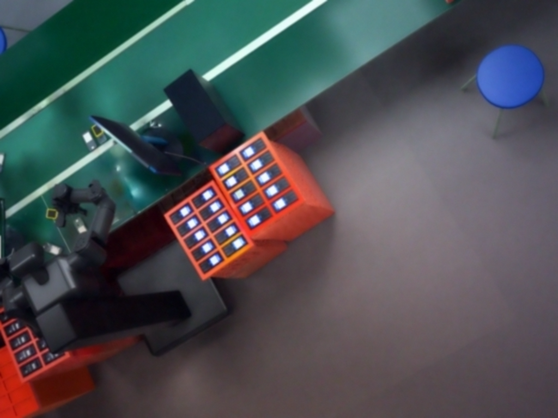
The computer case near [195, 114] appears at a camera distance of 3.18 m.
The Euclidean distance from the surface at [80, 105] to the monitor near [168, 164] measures 0.75 m.
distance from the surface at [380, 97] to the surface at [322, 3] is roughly 0.84 m
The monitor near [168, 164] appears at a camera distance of 3.30 m.
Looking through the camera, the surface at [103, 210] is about 3.06 m away.
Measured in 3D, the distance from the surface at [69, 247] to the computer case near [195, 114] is 1.10 m.
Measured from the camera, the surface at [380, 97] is 4.03 m away.
